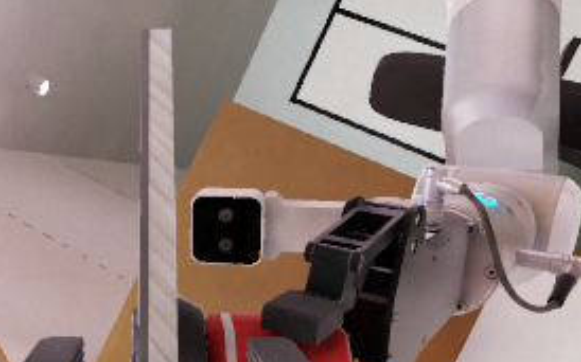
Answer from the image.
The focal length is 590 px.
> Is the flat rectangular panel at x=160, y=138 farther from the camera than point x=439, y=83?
nope
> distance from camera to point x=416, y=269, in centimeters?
It's roughly 23 cm from the lens.
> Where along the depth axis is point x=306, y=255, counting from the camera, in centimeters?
Point x=306, y=255 sits about 20 cm away.
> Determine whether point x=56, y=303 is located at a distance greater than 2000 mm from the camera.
nope
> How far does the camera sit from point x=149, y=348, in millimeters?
94 mm.
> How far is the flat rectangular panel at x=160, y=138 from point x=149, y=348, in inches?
That's roughly 2 in.
